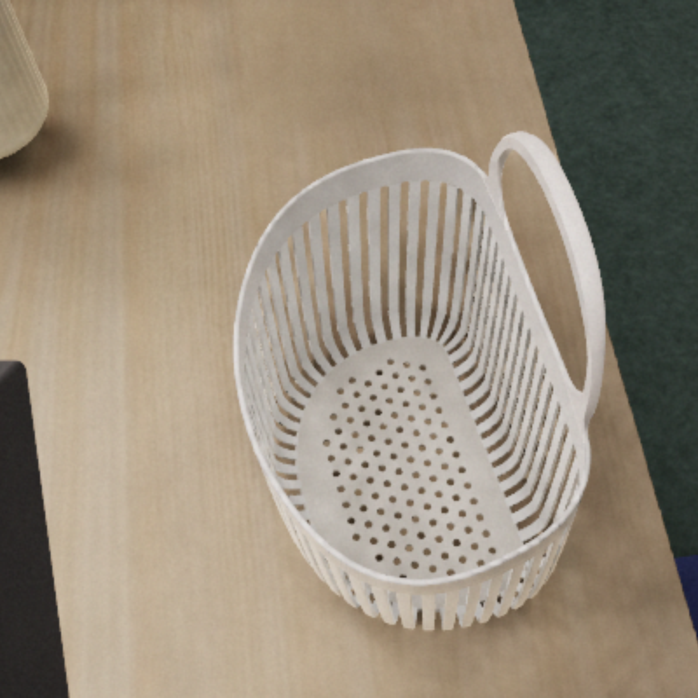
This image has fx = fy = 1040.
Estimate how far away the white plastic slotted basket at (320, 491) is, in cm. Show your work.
True size ≈ 16.1 cm
Opposite edges: (390, 153), (465, 626)
Apparent size = sqrt((465 - 390)^2 + (626 - 153)^2) = 479 px
Depth = focal length * true size / apparent size = 1040 * 16.1 / 479 = 35.0 cm
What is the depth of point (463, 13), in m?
0.501
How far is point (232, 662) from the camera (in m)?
0.352
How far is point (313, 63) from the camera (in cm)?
48.7
